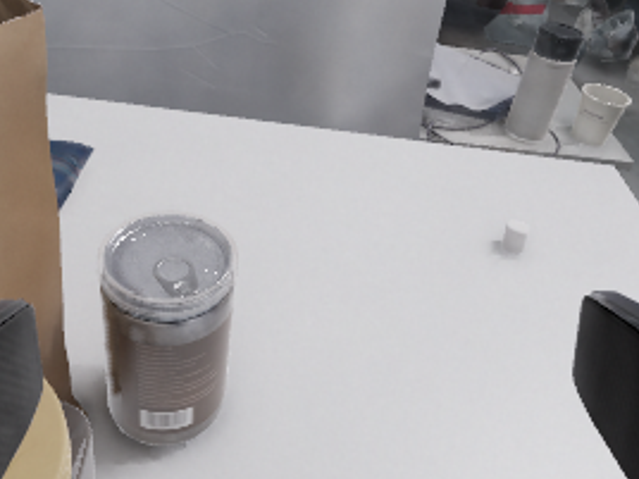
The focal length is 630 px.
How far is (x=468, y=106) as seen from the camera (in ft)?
3.376

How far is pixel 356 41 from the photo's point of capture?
0.880m

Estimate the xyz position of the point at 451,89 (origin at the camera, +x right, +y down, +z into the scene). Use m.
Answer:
(0.219, -0.261, 1.048)

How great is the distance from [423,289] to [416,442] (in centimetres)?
13.8

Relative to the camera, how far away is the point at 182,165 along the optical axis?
1.974ft

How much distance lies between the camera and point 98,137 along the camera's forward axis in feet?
2.030

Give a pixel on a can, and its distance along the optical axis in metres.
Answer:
[170, 268], 0.324 metres

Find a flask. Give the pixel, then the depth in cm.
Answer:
[537, 108], 99.2 cm

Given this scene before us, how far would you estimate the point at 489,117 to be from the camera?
105.7 centimetres

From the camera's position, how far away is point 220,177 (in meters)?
0.596

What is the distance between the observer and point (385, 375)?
17.67 inches

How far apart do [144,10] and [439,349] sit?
74.0 cm

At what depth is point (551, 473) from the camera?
16.24 inches

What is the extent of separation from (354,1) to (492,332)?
546mm

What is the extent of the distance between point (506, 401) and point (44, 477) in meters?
0.326

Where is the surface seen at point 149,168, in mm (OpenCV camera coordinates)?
(-163, -73, 591)
